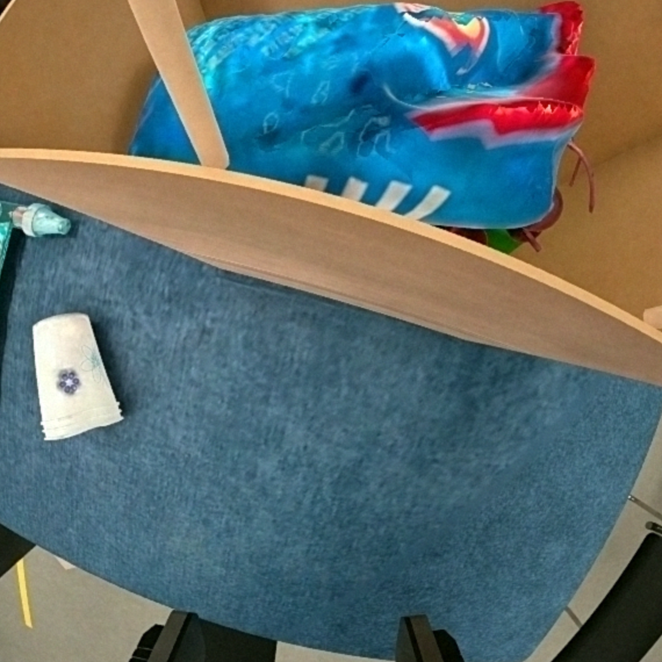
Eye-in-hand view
Looking at pixel 539,554 and the white paper cup at 62,389, the one further back is pixel 539,554.
Looking at pixel 263,304 and pixel 467,236, the one further back is pixel 263,304.
Looking at pixel 45,524 and pixel 103,34, the one further back is pixel 45,524.
Looking at pixel 383,473 and pixel 628,59, the one further back is pixel 383,473.
The 3D distance between pixel 103,34 and the white paper cup at 62,389 comes to 25.2 cm.
